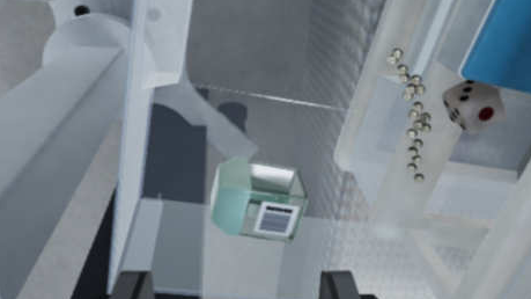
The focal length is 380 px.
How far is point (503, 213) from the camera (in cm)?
11.4
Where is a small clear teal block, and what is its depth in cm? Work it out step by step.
Pixel: (274, 183)
Endpoints: (270, 239), (279, 165)
Size in the image = sqrt((279 - 270)**2 + (239 - 165)**2) = 75 px
Real size ~ 3.0 cm
Distance = focal length * real size / size in the image = 380 * 3.0 / 75 = 15.2 cm
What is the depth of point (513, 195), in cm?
11.2
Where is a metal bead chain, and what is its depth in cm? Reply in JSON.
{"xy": [418, 123], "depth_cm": 15.8}
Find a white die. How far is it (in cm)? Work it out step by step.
Pixel: (479, 109)
Endpoints: (450, 117), (499, 92)
Size in the image = sqrt((499 - 450)**2 + (117 - 92)**2) = 55 px
Real size ~ 2.1 cm
Distance = focal length * real size / size in the image = 380 * 2.1 / 55 = 14.5 cm
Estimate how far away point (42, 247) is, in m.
0.299
